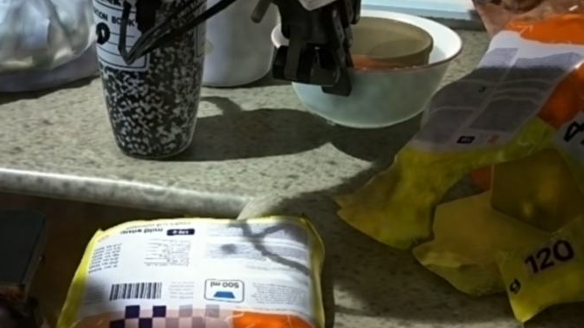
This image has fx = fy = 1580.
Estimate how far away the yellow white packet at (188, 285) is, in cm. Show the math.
Actual size ~ 15.7 cm
Opposite edges: (68, 291), (320, 280)
Size in pixels = sqrt((320 - 68)**2 + (291 - 280)**2) = 252 px
Distance = focal length * actual size / size in pixels = 1580 * 15.7 / 252 = 98.4 cm
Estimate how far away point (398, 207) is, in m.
1.064
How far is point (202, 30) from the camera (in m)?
1.191
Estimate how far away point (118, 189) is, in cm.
118.8
